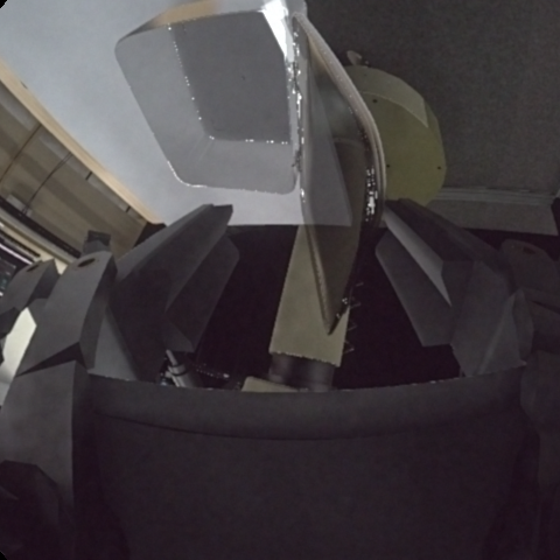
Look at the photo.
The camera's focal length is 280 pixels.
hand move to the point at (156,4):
Left by 6.7 inches, then up by 8.8 inches, then forward by 7.8 inches.
